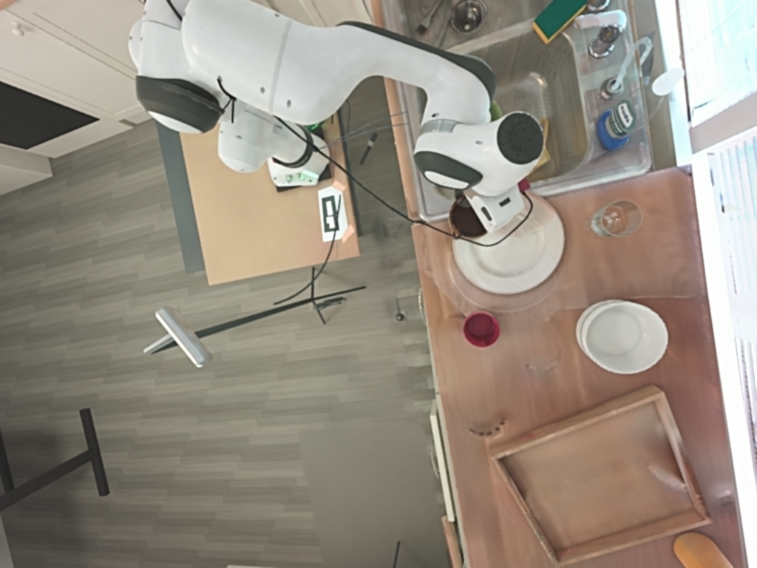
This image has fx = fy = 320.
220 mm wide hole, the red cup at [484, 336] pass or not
yes
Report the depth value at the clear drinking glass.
~737 mm
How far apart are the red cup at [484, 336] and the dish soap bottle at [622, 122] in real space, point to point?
~562 mm
